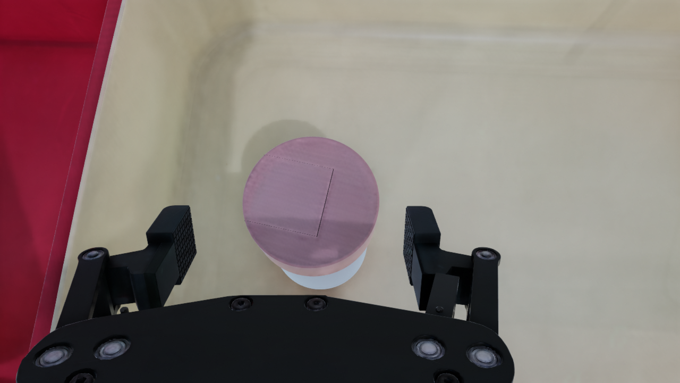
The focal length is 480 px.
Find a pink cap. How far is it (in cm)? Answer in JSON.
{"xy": [304, 190], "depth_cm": 17.3}
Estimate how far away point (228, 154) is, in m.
0.27
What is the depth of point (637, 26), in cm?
27.4
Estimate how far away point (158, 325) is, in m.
0.10
